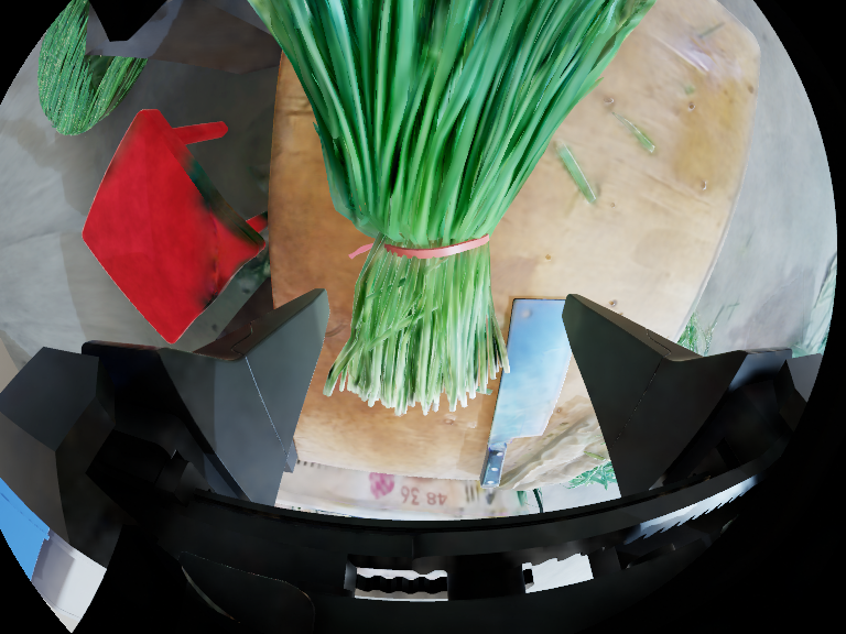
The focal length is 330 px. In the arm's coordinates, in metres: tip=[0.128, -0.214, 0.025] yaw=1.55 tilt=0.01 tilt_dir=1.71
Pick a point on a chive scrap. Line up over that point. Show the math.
Chive scrap: pixel (567, 161)
Where the gripper would land: (438, 240)
Gap right in the image ~ 0.094 m
Gap up in the image ~ 0.048 m
Image right, in the arm's axes = (cos(yaw), sin(yaw)) = (cos(1.55), sin(1.55)) = (0.021, 1.000)
Image up, in the arm's axes = (-sin(yaw), cos(yaw)) = (-1.000, 0.021)
Move = gap right * image right + gap up * image up = 0.094 * (0.021, 1.000) + 0.048 * (-1.000, 0.021) = (-0.046, 0.095) m
Target = tip + move = (0.128, -0.214) + (-0.046, 0.095) = (0.082, -0.119) m
Distance to move = sqrt((-0.046)**2 + 0.095**2) = 0.106 m
Already lined up (within 0.02 m)? 0.106 >= 0.02, so no
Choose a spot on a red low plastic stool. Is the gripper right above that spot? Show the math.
Red low plastic stool: pixel (159, 184)
Where the gripper would land: (438, 240)
Gap right in the image ~ -0.358 m
Gap up in the image ~ 0.036 m
Image right, in the arm's axes = (cos(yaw), sin(yaw)) = (cos(1.55), sin(1.55)) = (0.021, 1.000)
Image up, in the arm's axes = (-sin(yaw), cos(yaw)) = (-1.000, 0.021)
Move = gap right * image right + gap up * image up = -0.358 * (0.021, 1.000) + 0.036 * (-1.000, 0.021) = (-0.044, -0.357) m
Target = tip + move = (0.128, -0.214) + (-0.044, -0.357) = (0.084, -0.571) m
Distance to move = sqrt((-0.044)**2 + (-0.357)**2) = 0.360 m
Lined up (within 0.02 m)? 0.360 >= 0.02, so no
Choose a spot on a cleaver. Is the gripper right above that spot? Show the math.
Cleaver: pixel (530, 348)
Where the gripper would land: (438, 240)
Gap right in the image ~ 0.090 m
Gap up in the image ~ -0.114 m
Image right, in the arm's axes = (cos(yaw), sin(yaw)) = (cos(1.55), sin(1.55)) = (0.021, 1.000)
Image up, in the arm's axes = (-sin(yaw), cos(yaw)) = (-1.000, 0.021)
Move = gap right * image right + gap up * image up = 0.090 * (0.021, 1.000) + (-0.114) * (-1.000, 0.021) = (0.116, 0.088) m
Target = tip + move = (0.128, -0.214) + (0.116, 0.088) = (0.244, -0.126) m
Distance to move = sqrt(0.116**2 + 0.088**2) = 0.146 m
Lined up (within 0.02 m)? 0.146 >= 0.02, so no
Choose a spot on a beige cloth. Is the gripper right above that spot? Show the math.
Beige cloth: pixel (584, 446)
Where the gripper would land: (438, 240)
Gap right in the image ~ 0.199 m
Gap up in the image ~ -0.262 m
Image right, in the arm's axes = (cos(yaw), sin(yaw)) = (cos(1.55), sin(1.55)) = (0.021, 1.000)
Image up, in the arm's axes = (-sin(yaw), cos(yaw)) = (-1.000, 0.021)
Move = gap right * image right + gap up * image up = 0.199 * (0.021, 1.000) + (-0.262) * (-1.000, 0.021) = (0.266, 0.193) m
Target = tip + move = (0.128, -0.214) + (0.266, 0.193) = (0.394, -0.021) m
Distance to move = sqrt(0.266**2 + 0.193**2) = 0.329 m
Lined up (within 0.02 m)? 0.329 >= 0.02, so no
